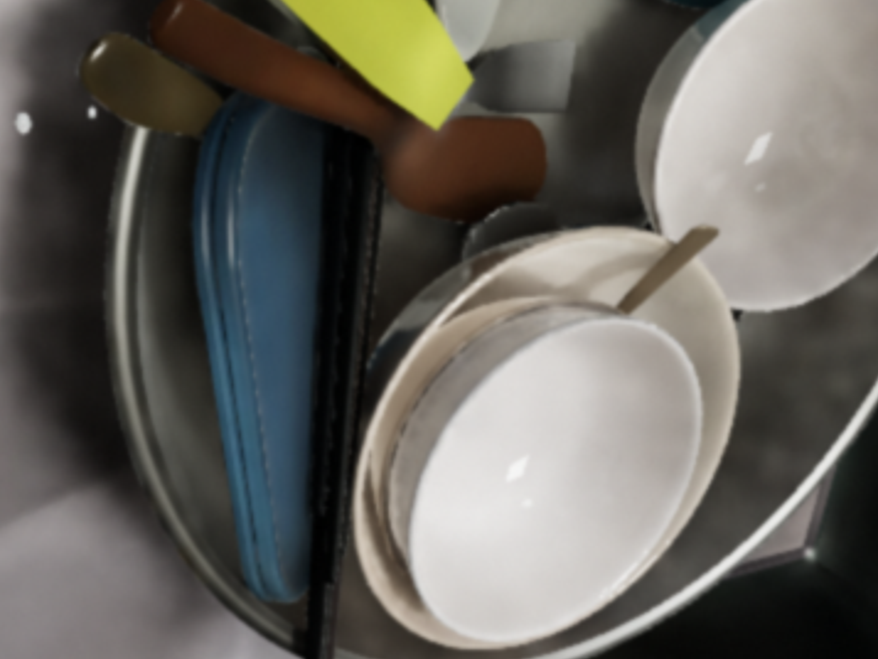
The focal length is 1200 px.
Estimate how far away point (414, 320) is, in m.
0.35
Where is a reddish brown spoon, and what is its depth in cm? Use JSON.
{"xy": [451, 185], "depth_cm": 37.9}
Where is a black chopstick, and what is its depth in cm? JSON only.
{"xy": [350, 296], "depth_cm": 33.7}
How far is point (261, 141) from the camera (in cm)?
28.7
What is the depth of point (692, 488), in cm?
42.4
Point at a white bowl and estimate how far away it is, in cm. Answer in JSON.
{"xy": [557, 419], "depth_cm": 41.9}
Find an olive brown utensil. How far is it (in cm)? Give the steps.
Location: (136, 72)
Endpoints: (125, 122), (166, 59)
Size in pixels = sqrt((166 - 125)^2 + (122 - 59)^2) = 75 px
True size: about 1.6 cm
Distance = focal length * true size / size in pixels = 1200 * 1.6 / 75 = 25.6 cm
